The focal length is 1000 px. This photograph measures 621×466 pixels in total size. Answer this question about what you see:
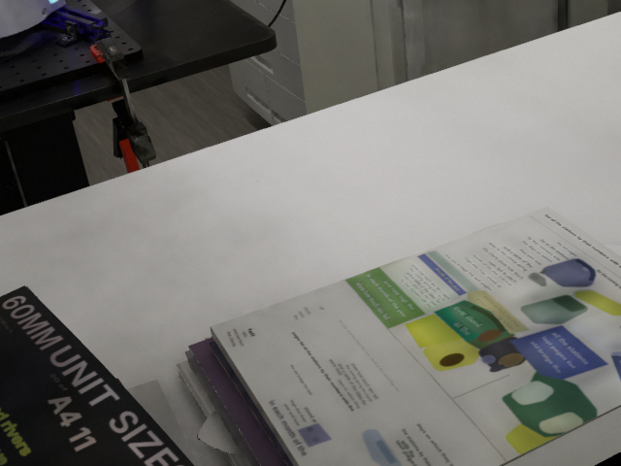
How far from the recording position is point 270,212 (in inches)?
33.46

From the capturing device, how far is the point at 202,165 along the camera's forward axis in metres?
0.937

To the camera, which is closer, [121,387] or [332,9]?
[121,387]

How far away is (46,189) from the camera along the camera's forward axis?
1201mm

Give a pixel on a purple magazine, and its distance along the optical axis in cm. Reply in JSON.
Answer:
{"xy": [238, 410], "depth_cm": 60.2}

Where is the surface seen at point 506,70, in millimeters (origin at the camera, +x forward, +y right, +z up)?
(1040, 205, 169)

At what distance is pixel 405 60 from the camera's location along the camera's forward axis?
200.5cm

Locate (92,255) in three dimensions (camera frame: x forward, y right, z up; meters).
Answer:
(0.823, -0.180, -0.019)

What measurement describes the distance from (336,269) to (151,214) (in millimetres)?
195

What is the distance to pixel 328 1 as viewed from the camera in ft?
6.980

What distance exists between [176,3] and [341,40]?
2.867 feet

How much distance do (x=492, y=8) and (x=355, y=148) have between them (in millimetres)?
1269

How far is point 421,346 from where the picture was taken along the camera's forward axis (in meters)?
0.608

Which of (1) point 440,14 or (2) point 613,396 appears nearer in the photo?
(2) point 613,396

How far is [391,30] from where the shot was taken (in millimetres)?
1959

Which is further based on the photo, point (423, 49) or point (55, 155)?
point (423, 49)

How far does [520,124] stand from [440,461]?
47.9 centimetres

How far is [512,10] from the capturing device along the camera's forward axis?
2117 millimetres
